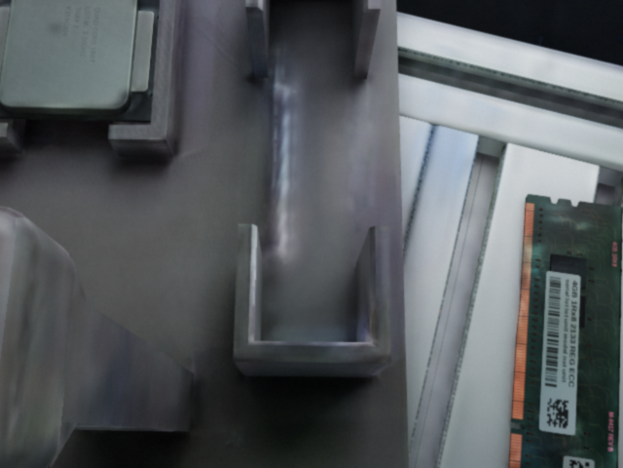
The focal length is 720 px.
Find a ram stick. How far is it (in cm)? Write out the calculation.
Pixel: (575, 256)
Edges: (517, 330), (619, 334)
Apparent span = √((619 − 517)² + (334 − 330)²) = 102 px
Actual span ≈ 3.1 cm
Depth = focal length × actual span ÷ apparent span = 720 × 3.1 ÷ 102 = 21.9 cm
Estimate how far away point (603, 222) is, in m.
0.23
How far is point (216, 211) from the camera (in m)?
0.22
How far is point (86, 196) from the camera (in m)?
0.22
